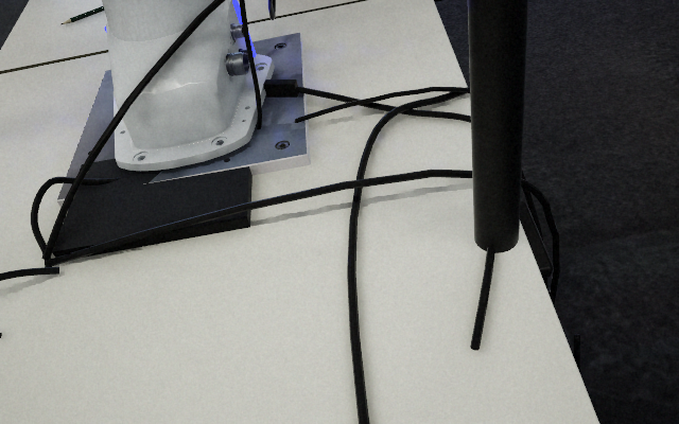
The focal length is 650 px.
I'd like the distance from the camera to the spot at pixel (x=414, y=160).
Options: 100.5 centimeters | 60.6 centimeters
60.6 centimeters
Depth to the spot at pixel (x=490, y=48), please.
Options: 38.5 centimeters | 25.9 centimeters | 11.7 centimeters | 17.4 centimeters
38.5 centimeters
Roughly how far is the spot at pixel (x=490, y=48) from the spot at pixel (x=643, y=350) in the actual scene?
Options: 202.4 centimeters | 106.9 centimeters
106.9 centimeters
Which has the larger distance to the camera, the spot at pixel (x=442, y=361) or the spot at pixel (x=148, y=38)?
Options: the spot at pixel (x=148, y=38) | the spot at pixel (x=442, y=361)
the spot at pixel (x=148, y=38)
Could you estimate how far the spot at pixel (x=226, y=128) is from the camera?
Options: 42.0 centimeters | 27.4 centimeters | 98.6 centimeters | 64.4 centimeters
64.4 centimeters
